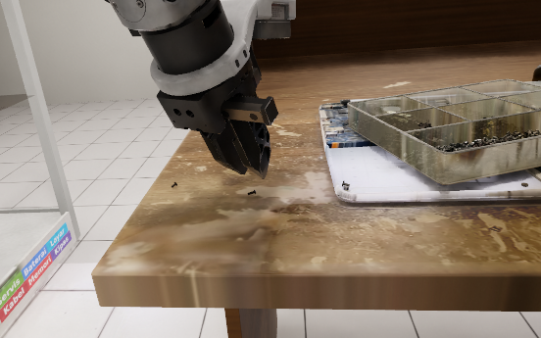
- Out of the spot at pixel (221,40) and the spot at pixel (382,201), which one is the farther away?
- The spot at pixel (382,201), I'd say.
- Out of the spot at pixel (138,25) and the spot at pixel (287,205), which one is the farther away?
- The spot at pixel (287,205), I'd say.
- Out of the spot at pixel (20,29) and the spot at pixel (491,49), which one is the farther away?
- The spot at pixel (20,29), I'd say.
